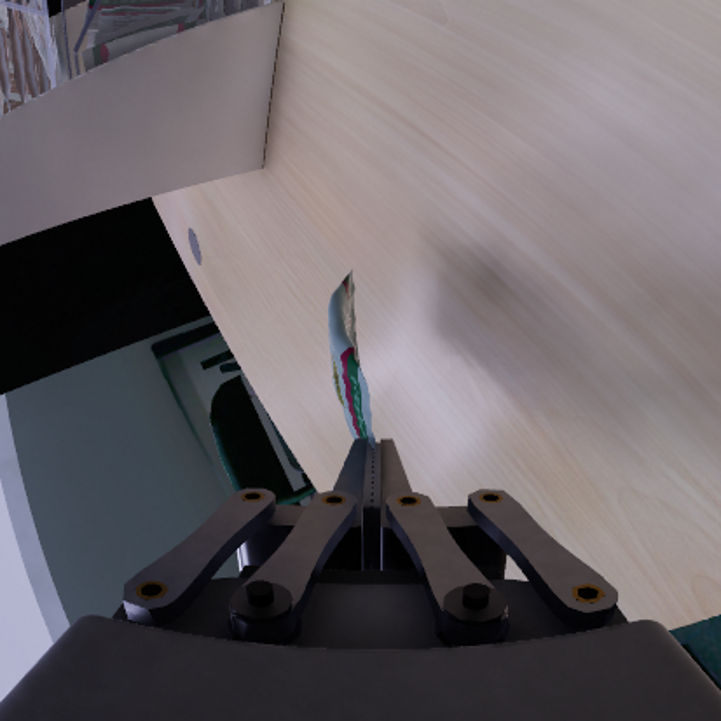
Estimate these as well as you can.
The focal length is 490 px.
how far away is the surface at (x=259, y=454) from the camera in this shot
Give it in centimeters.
150.8
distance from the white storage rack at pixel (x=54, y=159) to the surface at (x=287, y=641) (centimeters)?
26.7
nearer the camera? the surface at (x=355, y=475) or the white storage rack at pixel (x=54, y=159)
surface at (x=355, y=475)
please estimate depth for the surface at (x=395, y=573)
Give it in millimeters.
91
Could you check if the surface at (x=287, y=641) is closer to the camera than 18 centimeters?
yes
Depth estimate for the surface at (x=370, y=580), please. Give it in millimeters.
89
